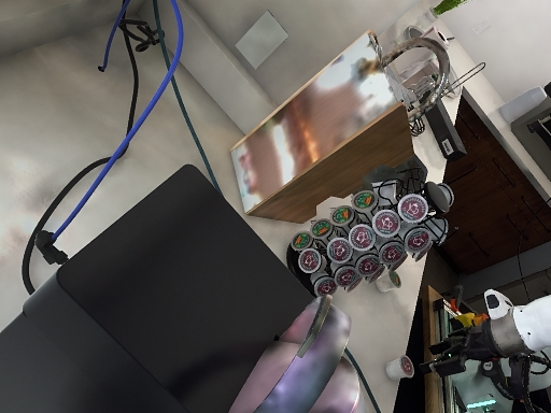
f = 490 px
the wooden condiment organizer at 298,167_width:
10 inches.
